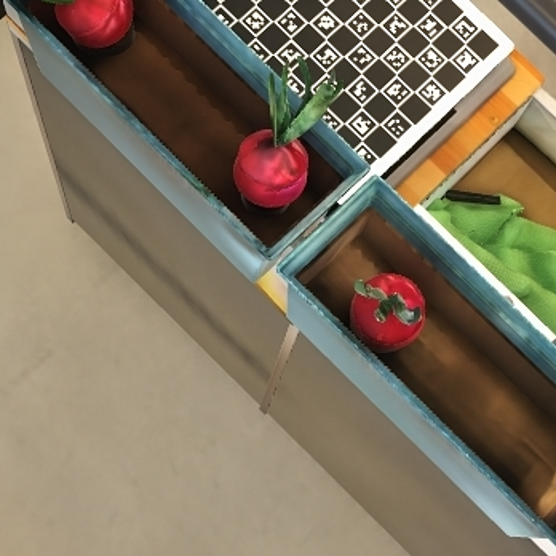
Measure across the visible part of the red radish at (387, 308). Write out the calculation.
Physical span ~ 5.1 cm
Opposite edges: (387, 273), (387, 349)
Span in the image = 349 - 273 = 76 px
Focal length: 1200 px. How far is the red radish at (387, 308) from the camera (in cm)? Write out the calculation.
Distance from the camera = focal length * physical span / span in the image = 1200 * 5.1 / 76 = 80.5 cm
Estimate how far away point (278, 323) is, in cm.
108.8
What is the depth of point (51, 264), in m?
1.52
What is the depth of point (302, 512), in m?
1.48
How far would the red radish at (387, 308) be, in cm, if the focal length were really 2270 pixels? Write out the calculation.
Distance from the camera = focal length * physical span / span in the image = 2270 * 5.1 / 76 = 152.3 cm
